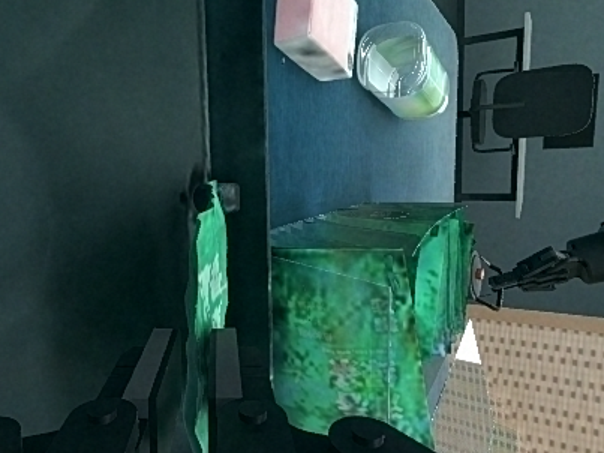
Judging by eye, the clear bottle at pixel (411, 92) is 16.1 inches from the camera.
The distance between the lens and the spot at (138, 33) is 6.5 inches.
The spot at (141, 414) and the spot at (140, 278) are 3.9 inches apart.
Taking depth into account, the clear bottle at pixel (411, 92) and the spot at (174, 51) are 10.7 inches apart.
Between the green tea sachet at pixel (212, 246) and the spot at (141, 414), the one that comes first in depth is the spot at (141, 414).
Of the spot at (140, 278) and the spot at (516, 356), the more remote from the camera is the spot at (516, 356).
